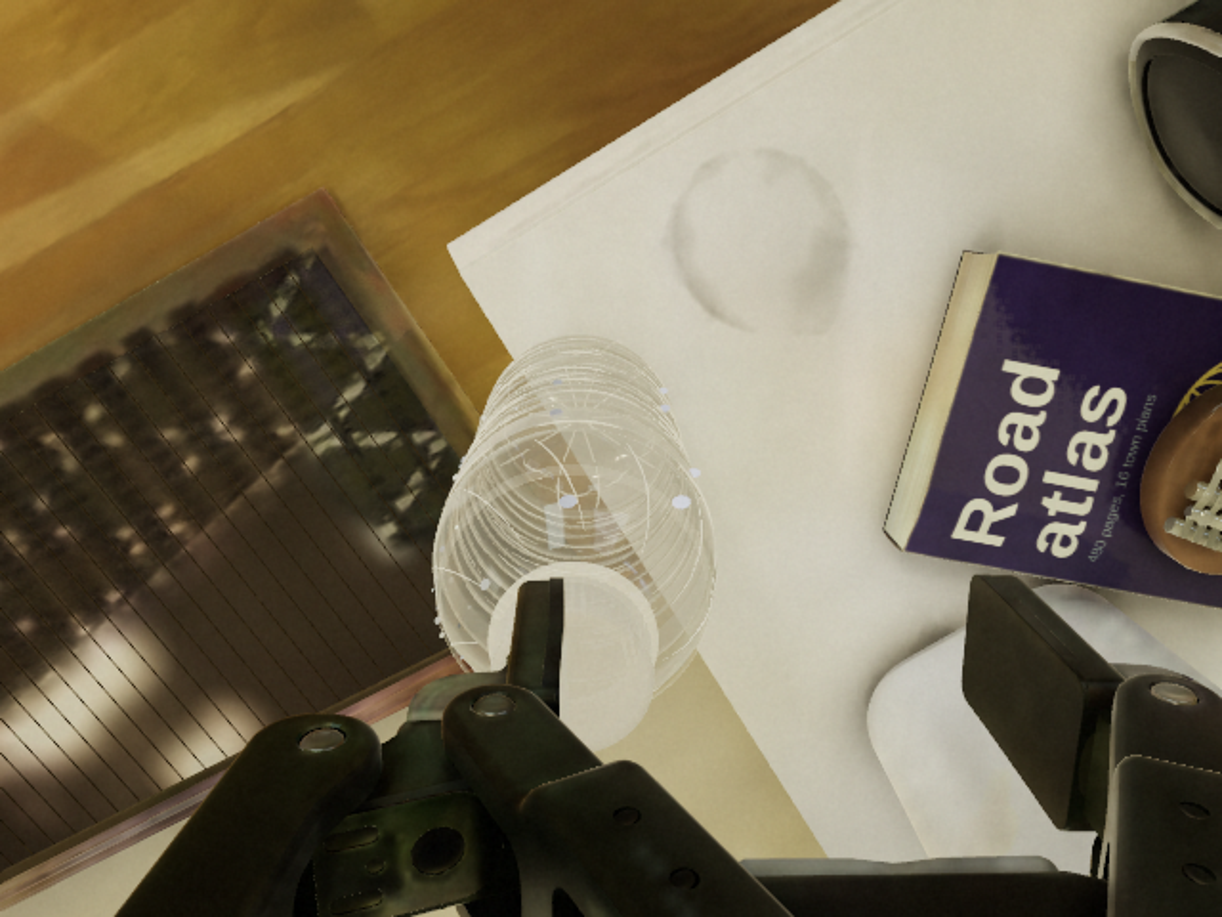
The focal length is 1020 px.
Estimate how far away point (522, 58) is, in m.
0.944
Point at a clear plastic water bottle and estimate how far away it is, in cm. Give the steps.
Position in the image: (577, 495)
Opposite edges: (450, 491), (713, 529)
Apparent size = √((713 - 450)² + (529 - 491)²) = 266 px
True size ≈ 5.6 cm
Distance from the camera = focal length × true size / apparent size = 1020 × 5.6 / 266 = 21.5 cm
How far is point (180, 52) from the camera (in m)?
0.937
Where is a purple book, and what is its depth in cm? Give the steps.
Position in the image: (1056, 390)
Opposite edges: (1050, 578), (1105, 273)
Apparent size = √((1105 - 1050)² + (578 - 273)²) = 310 px
True size ≈ 10.6 cm
Distance from the camera = focal length × true size / apparent size = 1020 × 10.6 / 310 = 34.9 cm
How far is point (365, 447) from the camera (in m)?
1.051
